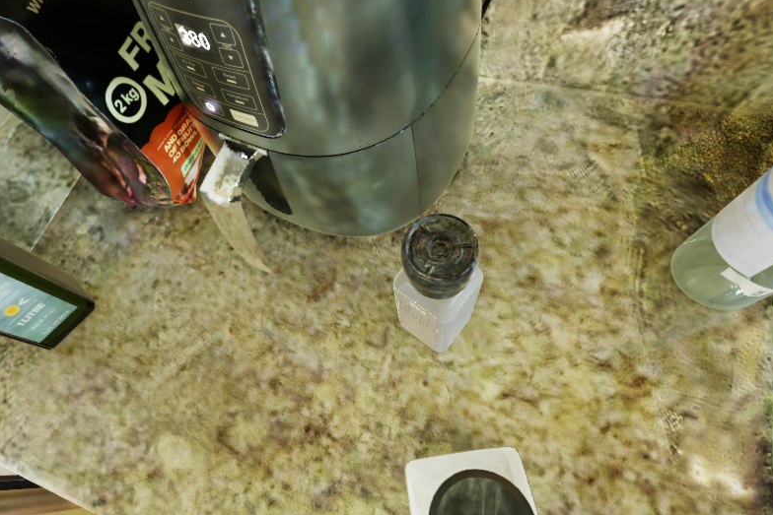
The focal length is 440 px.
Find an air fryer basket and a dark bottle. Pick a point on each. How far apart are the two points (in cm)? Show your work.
Air fryer basket: at (376, 196), depth ≈ 38.7 cm
Dark bottle: at (6, 293), depth ≈ 41.3 cm
Gap across the image ≈ 35.7 cm
Depth gap = 41.3 - 38.7 = 2.6 cm
Total distance = √(gap across the image² + depth gap²) = √(35.7² + 2.6²) = 35.8 cm
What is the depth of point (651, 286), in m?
0.422
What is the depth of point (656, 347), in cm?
40.0
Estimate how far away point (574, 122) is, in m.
0.510
